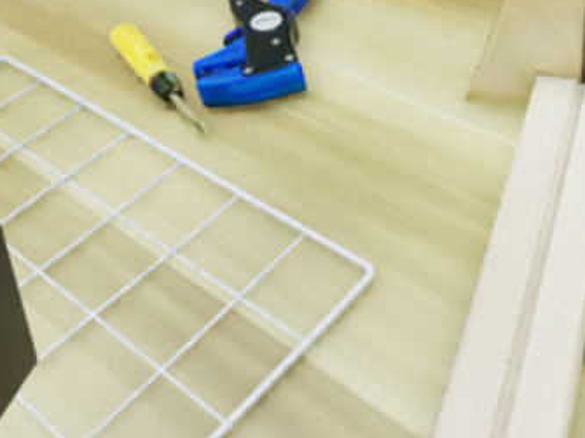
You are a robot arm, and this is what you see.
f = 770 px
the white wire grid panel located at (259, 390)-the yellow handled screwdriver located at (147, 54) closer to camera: The white wire grid panel.
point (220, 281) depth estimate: 39.1 cm.
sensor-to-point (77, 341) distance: 38.5 cm.
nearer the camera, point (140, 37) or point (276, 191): Point (276, 191).
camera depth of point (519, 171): 36.5 cm.
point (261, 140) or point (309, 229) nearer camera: Point (309, 229).
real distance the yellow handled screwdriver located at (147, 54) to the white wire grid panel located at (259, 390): 26.5 cm.
